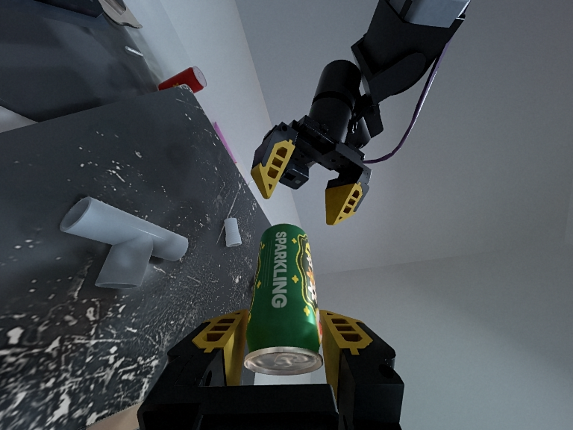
depth from camera for the spot at <368, 375>
Give it in m. Number only. 0.075
Please identify which of the green can at <295, 334> and the spot at <406, 57> is nearest the camera. green can at <295, 334>
Is it the spot at <289, 343> or the spot at <268, 192> that's farther from the camera? spot at <268, 192>
In this picture, how far from the camera is the spot at <401, 382>? Give it in m. Number only. 0.072
The spot at <327, 133> and the spot at <284, 358>: which one is nearer to the camera? spot at <284, 358>
how far is the spot at <289, 343> from the green can at <295, 334> in real life
Give it in m. Number only. 0.006
